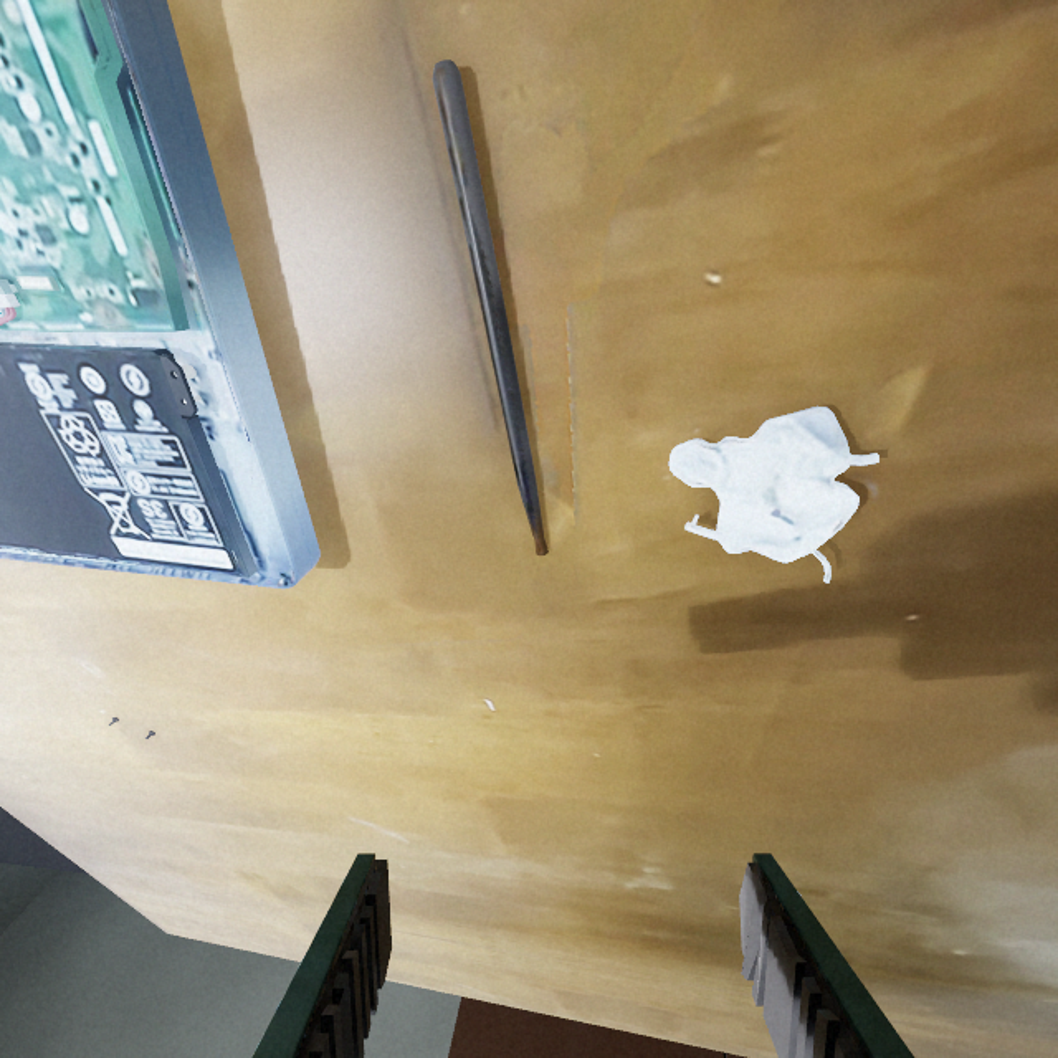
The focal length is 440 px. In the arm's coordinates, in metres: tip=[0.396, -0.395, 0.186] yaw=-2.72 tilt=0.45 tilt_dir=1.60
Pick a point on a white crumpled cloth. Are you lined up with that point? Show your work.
White crumpled cloth: pixel (794, 509)
Where the gripper would land: (591, 609)
Error right in the image ≈ 0.060 m
Error up in the image ≈ 0.060 m
Image right, in the arm's axes = (cos(yaw), sin(yaw)) = (cos(-2.72), sin(-2.72)) = (-0.912, -0.409)
Image up, in the arm's axes = (-sin(yaw), cos(yaw)) = (0.409, -0.912)
Move = error right × image right + error up × image up = 0.060 × (-0.912, -0.409) + 0.060 × (0.409, -0.912) = (-0.030, -0.079) m
Goal = tip + move = (0.396, -0.395) + (-0.030, -0.079) = (0.366, -0.474) m
Distance to move = √((-0.030)² + (-0.079)²) = 0.085 m
Lined up (within 0.02 m)? 0.085 ≥ 0.02, so no
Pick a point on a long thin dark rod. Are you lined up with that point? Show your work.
Long thin dark rod: pixel (488, 288)
Where the gripper would land: (591, 609)
Error right in the image ≈ -0.038 m
Error up in the image ≈ 0.120 m
Image right, in the arm's axes = (cos(yaw), sin(yaw)) = (cos(-2.72), sin(-2.72)) = (-0.912, -0.409)
Image up, in the arm's axes = (-sin(yaw), cos(yaw)) = (0.409, -0.912)
Move = error right × image right + error up × image up = -0.038 × (-0.912, -0.409) + 0.120 × (0.409, -0.912) = (0.084, -0.094) m
Goal = tip + move = (0.396, -0.395) + (0.084, -0.094) = (0.480, -0.489) m
Distance to move = √(0.084² + (-0.094)²) = 0.126 m
Lined up (within 0.02 m)? 0.126 ≥ 0.02, so no
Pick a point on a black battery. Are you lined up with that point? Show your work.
Black battery: pixel (78, 453)
Where the gripper would land: (591, 609)
Error right in the image ≈ -0.195 m
Error up in the image ≈ 0.064 m
Image right, in the arm's axes = (cos(yaw), sin(yaw)) = (cos(-2.72), sin(-2.72)) = (-0.912, -0.409)
Image up, in the arm's axes = (-sin(yaw), cos(yaw)) = (0.409, -0.912)
Move = error right × image right + error up × image up = -0.195 × (-0.912, -0.409) + 0.064 × (0.409, -0.912) = (0.204, 0.021) m
Goal = tip + move = (0.396, -0.395) + (0.204, 0.021) = (0.600, -0.374) m
Distance to move = √(0.204² + 0.021²) = 0.205 m
Lined up (within 0.02 m)? 0.205 ≥ 0.02, so no
